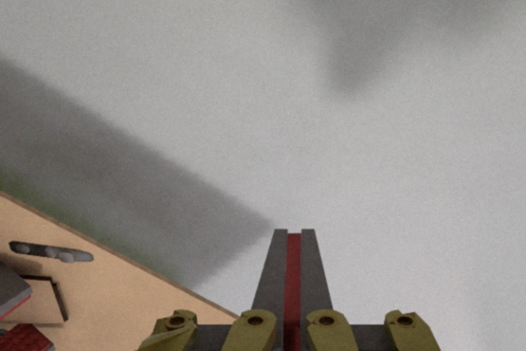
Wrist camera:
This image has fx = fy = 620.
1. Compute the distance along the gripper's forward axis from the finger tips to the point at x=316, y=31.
7.3 cm
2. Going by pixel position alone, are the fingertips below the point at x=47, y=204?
yes
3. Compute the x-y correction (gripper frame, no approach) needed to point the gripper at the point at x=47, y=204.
14.4 cm to the left; 3.4 cm down
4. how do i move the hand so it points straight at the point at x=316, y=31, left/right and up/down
0.9 cm to the right; 7.1 cm up
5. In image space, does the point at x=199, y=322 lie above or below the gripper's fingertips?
below
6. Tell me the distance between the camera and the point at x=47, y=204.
35.7 cm
